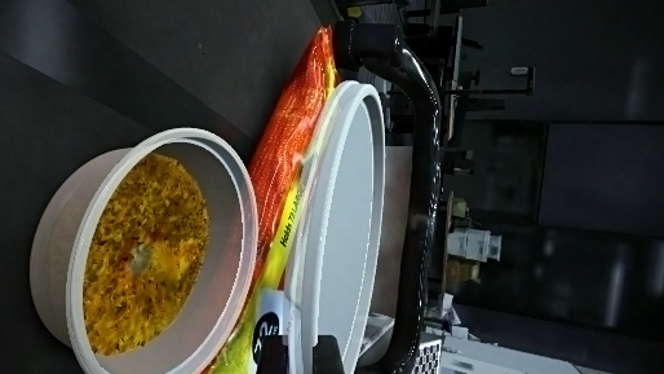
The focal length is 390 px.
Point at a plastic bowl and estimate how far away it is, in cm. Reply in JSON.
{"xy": [230, 242], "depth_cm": 23.0}
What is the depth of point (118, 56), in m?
0.179
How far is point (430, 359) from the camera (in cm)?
101.3
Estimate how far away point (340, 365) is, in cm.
9.0
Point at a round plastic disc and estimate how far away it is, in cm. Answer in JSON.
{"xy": [336, 249], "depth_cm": 13.3}
